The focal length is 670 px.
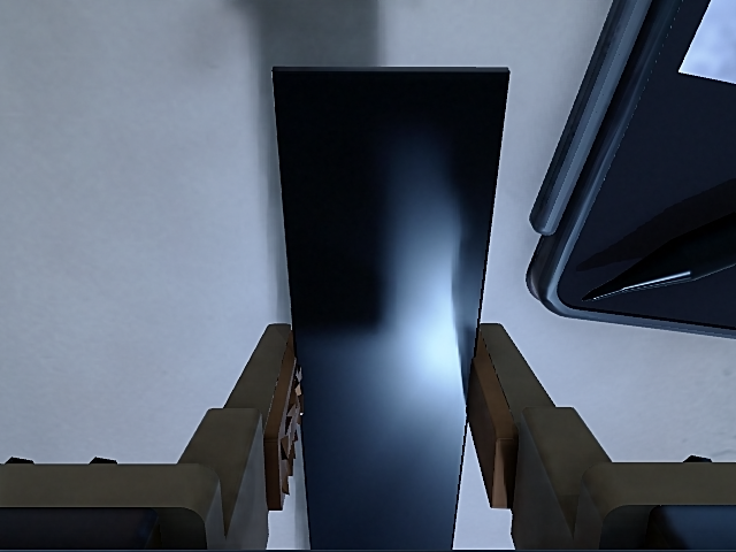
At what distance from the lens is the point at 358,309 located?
4.10 inches

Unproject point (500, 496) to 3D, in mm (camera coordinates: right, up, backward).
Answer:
(18, -30, -91)

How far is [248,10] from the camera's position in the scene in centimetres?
15.2

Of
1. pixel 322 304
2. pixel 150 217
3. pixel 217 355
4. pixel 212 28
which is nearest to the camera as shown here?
pixel 322 304

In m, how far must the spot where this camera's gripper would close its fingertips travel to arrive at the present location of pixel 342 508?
0.033

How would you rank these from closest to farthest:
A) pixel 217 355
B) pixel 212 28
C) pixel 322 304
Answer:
1. pixel 322 304
2. pixel 212 28
3. pixel 217 355

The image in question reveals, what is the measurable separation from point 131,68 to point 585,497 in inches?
5.54

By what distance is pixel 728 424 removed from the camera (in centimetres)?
23.8

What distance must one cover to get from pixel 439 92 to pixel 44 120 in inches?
4.68

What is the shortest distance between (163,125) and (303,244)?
0.282 feet

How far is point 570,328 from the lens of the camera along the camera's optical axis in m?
0.209

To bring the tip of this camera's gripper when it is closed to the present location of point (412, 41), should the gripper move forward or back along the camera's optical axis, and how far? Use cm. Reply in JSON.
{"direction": "forward", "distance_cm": 3.5}

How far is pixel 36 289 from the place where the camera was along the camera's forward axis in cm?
19.0

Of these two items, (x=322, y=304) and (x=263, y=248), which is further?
(x=263, y=248)

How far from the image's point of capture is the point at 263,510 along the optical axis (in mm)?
89

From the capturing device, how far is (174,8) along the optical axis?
15.0cm

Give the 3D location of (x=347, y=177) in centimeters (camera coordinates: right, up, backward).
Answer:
(-0.3, 1.4, -9.2)

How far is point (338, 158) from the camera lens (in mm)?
90

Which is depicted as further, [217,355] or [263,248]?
[217,355]

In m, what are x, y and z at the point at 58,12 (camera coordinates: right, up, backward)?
(-0.070, 0.059, -0.149)

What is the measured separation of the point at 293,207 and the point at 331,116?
15 millimetres

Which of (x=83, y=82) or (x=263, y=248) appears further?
(x=263, y=248)

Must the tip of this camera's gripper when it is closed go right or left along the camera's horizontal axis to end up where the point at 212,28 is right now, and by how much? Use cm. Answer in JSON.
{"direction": "left", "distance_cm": 3.9}

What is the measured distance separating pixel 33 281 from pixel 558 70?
0.153 metres

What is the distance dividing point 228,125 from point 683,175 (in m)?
0.113

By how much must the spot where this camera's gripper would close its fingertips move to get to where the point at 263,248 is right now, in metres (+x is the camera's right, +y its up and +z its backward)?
(-0.032, 0.023, -0.064)

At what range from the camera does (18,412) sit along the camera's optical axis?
8.51 inches
